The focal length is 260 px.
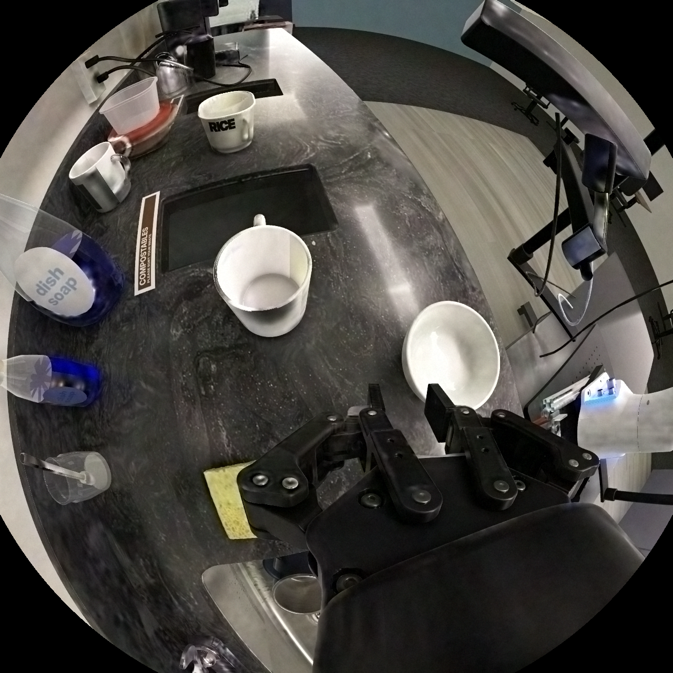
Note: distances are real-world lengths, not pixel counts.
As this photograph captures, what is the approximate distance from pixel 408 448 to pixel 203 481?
0.818ft

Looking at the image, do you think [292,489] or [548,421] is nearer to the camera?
[292,489]

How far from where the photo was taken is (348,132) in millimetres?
389

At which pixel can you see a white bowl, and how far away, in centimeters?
[457,362], 28.8 centimeters

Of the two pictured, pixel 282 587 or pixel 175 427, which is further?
pixel 282 587

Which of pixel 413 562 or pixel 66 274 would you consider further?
pixel 66 274

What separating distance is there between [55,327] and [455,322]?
1.713 ft

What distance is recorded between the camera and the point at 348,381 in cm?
27.5

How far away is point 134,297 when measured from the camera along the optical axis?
0.26 metres

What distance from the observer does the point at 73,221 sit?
24.4cm

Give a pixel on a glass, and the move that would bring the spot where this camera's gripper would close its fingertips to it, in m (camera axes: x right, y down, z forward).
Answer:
[94,469], offset (-0.310, 0.108, 0.017)

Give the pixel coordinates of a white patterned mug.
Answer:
(220, 120)

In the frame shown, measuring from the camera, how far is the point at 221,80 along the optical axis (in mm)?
425

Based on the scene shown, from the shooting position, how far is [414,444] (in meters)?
0.27

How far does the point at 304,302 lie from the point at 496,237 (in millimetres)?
1744

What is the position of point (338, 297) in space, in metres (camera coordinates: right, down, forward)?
(0.003, -0.045, 0.298)

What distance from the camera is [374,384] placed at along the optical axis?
6.01 inches

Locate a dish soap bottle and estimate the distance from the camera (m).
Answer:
(76, 286), 0.177 m

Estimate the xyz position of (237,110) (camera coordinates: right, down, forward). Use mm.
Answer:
(-177, -405, 322)

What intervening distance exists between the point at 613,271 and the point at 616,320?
0.28 m

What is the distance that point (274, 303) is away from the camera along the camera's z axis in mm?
278
